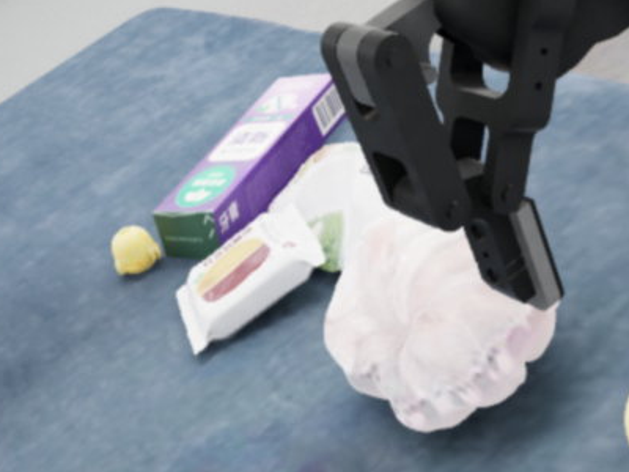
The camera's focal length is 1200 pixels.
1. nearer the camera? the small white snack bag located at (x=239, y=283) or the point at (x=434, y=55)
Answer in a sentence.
Looking at the small white snack bag located at (x=239, y=283) and the point at (x=434, y=55), the camera sits closer to the small white snack bag located at (x=239, y=283).
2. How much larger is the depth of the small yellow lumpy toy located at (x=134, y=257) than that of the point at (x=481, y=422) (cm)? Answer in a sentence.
Measured from the camera, the small yellow lumpy toy located at (x=134, y=257) sits behind the point at (x=481, y=422) by 23.9 cm.
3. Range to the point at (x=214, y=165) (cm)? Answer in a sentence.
Seen from the camera, the point at (x=214, y=165) lies at a depth of 86.1 cm.
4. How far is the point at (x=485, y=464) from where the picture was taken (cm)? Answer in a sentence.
The point at (x=485, y=464) lies at roughly 57.0 cm from the camera.
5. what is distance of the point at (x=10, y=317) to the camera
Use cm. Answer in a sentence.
From where the picture was taken, the point at (x=10, y=317) is about 86.4 cm away.
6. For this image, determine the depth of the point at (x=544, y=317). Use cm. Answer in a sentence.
Looking through the camera, the point at (x=544, y=317) is about 56.3 cm away.
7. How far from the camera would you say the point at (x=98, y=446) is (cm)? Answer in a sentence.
The point at (x=98, y=446) has a depth from the camera of 69.5 cm.
